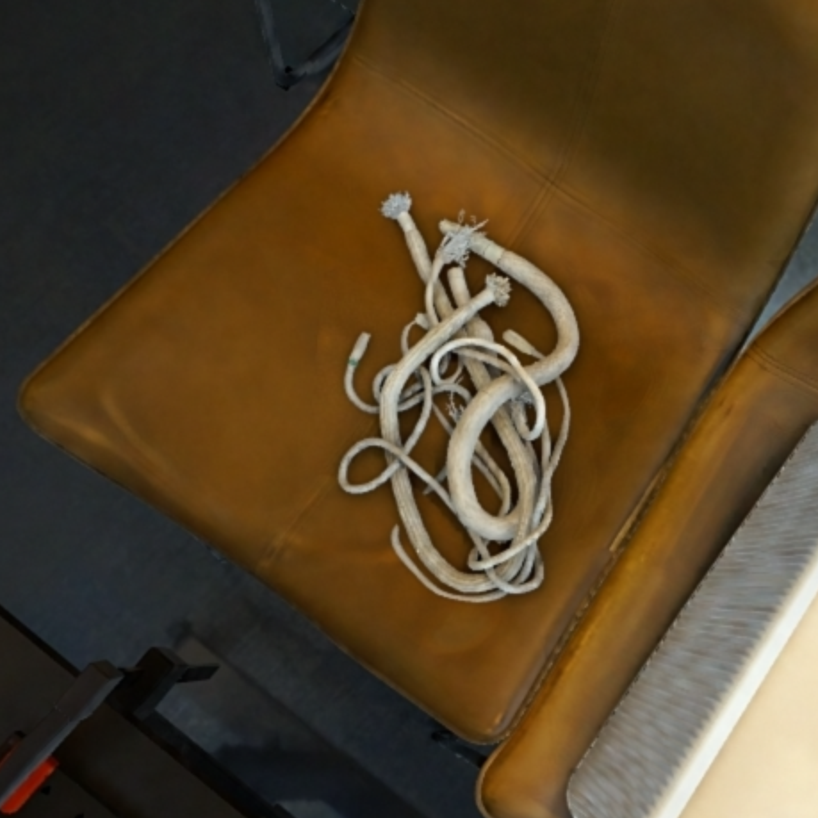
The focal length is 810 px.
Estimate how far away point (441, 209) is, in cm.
70.7
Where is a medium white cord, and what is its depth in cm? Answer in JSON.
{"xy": [441, 257], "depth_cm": 67.9}
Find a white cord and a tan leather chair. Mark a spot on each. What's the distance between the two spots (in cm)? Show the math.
White cord: pixel (521, 423), depth ≈ 63.8 cm
Tan leather chair: pixel (695, 68), depth ≈ 54.0 cm
Difference in the image plane ≈ 26.2 cm
Depth difference = 63.8 − 54.0 = 9.8 cm
Distance = √(difference in the image plane² + depth difference²) = √(26.2² + 9.8²) = 28.0 cm
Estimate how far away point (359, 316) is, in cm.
67.6
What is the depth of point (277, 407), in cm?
65.2
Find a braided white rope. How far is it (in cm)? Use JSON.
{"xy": [412, 359], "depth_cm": 64.2}
